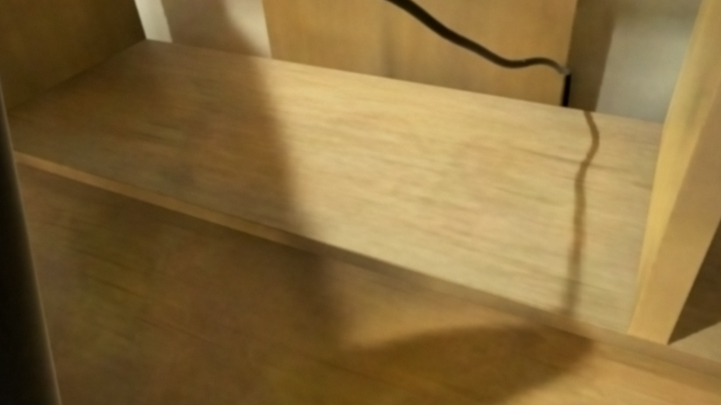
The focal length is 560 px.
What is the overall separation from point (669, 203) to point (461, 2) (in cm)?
28.4

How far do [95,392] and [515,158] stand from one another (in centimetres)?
32.3

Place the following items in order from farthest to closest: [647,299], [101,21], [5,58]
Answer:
1. [101,21]
2. [5,58]
3. [647,299]

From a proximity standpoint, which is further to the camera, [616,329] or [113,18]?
[113,18]

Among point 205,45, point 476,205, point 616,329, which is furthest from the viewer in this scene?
point 205,45

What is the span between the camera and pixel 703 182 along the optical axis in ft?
0.76

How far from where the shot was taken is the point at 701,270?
0.33 m

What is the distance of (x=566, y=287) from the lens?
32.6cm

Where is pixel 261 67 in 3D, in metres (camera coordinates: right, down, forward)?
(-0.104, -0.142, 0.599)

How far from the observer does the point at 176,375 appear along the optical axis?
311 millimetres

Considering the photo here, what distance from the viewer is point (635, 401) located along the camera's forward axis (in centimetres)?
27.9

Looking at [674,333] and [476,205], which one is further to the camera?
[476,205]

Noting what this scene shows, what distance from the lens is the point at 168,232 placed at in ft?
1.35

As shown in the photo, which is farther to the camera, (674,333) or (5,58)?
(5,58)

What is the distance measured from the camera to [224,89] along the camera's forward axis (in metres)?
0.56

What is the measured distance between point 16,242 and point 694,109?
27.9 cm

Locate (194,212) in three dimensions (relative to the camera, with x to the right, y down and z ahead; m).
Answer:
(-0.122, 0.008, 0.419)

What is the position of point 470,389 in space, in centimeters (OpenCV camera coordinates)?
(5.8, 9.8, 29.1)

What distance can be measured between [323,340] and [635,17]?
37.0 cm

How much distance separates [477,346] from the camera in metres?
0.31

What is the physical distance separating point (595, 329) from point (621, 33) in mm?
290

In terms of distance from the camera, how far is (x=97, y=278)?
0.38 meters

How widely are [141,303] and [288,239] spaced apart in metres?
0.10
